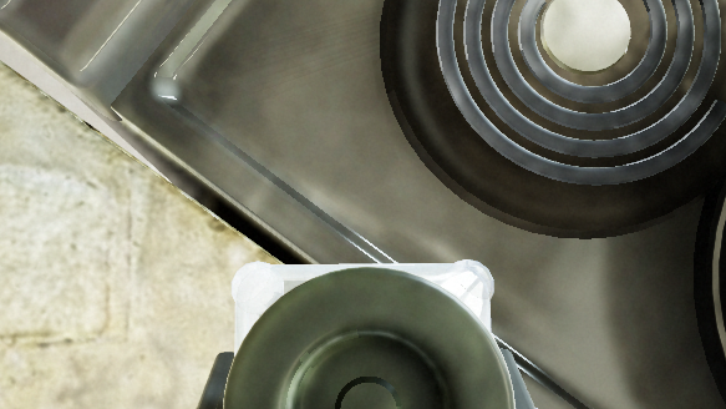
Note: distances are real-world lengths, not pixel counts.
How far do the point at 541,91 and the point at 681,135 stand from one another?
6.9 cm

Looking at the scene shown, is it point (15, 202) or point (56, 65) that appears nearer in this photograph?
point (56, 65)

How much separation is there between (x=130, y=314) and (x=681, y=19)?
0.29 metres

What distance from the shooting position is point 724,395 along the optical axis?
0.39m

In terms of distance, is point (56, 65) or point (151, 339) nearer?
point (56, 65)

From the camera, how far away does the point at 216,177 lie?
39.2cm

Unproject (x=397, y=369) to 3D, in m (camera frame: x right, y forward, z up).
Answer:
(0.006, 0.155, -0.029)

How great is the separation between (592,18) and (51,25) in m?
0.24

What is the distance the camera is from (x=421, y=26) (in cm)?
41.2

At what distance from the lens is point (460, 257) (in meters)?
0.40

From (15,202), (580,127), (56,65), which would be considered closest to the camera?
(56,65)

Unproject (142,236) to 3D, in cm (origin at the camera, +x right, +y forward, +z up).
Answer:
(-10.6, 41.5, -1.5)

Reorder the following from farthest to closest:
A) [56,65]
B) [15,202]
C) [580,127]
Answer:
[15,202]
[580,127]
[56,65]

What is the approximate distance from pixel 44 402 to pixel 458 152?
226mm

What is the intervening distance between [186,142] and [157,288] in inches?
2.86

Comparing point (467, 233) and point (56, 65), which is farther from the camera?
point (467, 233)

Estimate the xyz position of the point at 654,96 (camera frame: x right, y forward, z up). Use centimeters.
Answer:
(13.1, 39.1, 4.9)

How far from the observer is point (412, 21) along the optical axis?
409mm

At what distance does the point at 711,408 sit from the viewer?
390 millimetres

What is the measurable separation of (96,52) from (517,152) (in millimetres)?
186

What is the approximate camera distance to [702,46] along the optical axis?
416mm

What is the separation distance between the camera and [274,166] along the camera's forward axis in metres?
0.40

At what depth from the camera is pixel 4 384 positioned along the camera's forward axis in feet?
1.32
